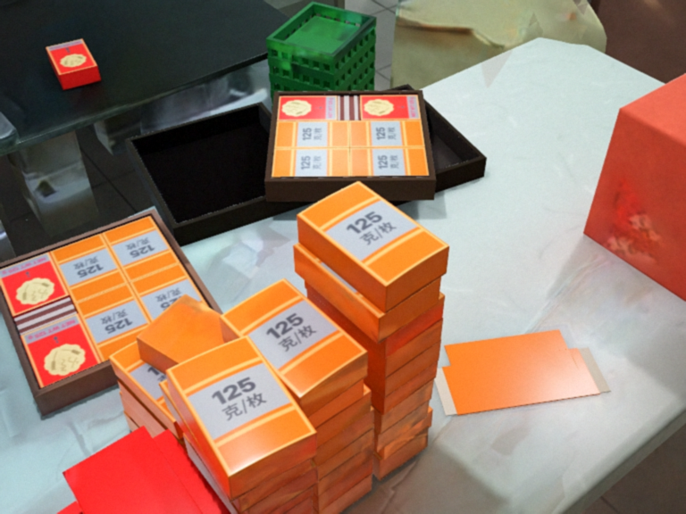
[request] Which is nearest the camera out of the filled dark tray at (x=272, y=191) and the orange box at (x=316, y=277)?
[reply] the orange box
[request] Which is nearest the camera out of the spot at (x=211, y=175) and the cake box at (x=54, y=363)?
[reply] the cake box at (x=54, y=363)
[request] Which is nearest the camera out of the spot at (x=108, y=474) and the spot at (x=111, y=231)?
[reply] the spot at (x=108, y=474)
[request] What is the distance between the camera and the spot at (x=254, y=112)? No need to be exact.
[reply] 6 feet
